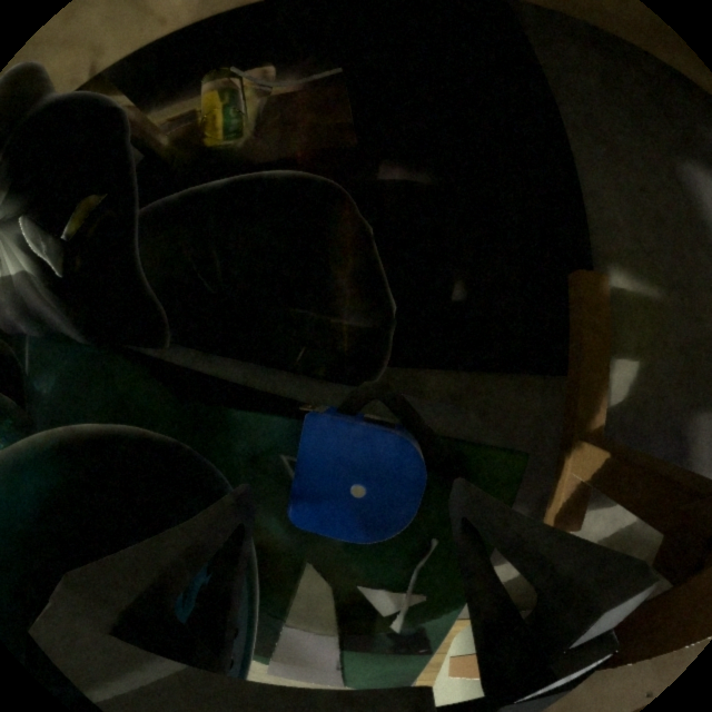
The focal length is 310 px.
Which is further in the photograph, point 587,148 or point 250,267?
point 587,148

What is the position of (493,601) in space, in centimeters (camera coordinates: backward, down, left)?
(-7.1, 7.7, -4.3)

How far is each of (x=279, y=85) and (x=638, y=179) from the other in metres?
0.52

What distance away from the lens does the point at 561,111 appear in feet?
0.96

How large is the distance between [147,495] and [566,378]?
0.38 meters

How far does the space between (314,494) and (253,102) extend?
0.46 meters

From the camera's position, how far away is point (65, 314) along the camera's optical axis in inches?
6.30

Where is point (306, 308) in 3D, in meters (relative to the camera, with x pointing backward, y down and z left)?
(-0.230, -0.035, 0.037)

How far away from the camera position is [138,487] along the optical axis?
7.6cm

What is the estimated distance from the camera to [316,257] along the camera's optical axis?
20.4 centimetres

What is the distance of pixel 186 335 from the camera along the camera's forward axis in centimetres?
26.1

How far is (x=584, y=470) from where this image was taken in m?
0.24

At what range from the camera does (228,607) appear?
0.230 ft

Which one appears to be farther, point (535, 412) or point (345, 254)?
point (535, 412)

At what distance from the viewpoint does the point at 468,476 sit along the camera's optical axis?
0.477 ft

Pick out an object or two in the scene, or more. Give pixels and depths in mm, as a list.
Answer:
- blue d-shaped case (340, 466): 129 mm
- long paper offcut (315, 653): 157 mm
- yellow green tin (221, 119): 310 mm
- white paper scrap (377, 600): 153 mm

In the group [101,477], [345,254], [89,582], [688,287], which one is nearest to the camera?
[89,582]

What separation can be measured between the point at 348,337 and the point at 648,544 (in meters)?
0.55
